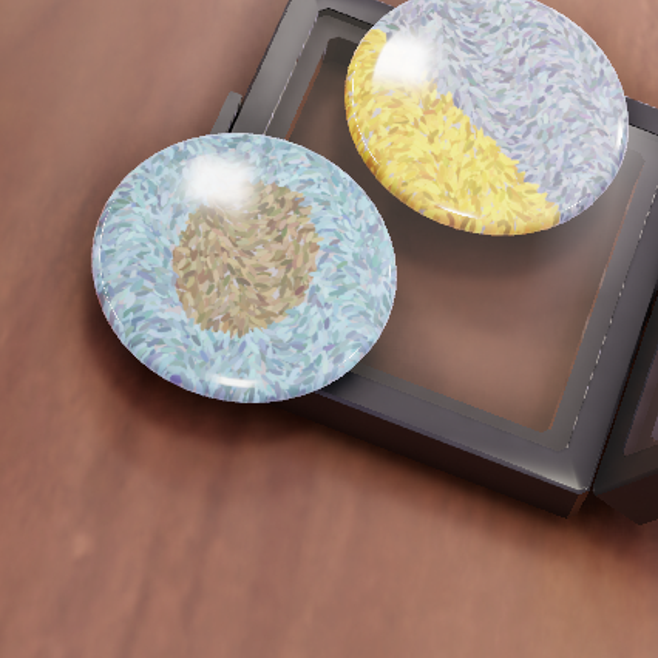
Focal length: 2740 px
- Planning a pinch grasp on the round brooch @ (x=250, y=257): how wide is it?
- About 4.4 cm across.
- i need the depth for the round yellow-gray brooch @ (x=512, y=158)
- Approximately 41.1 cm.
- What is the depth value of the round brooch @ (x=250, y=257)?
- Estimated at 39.3 cm.
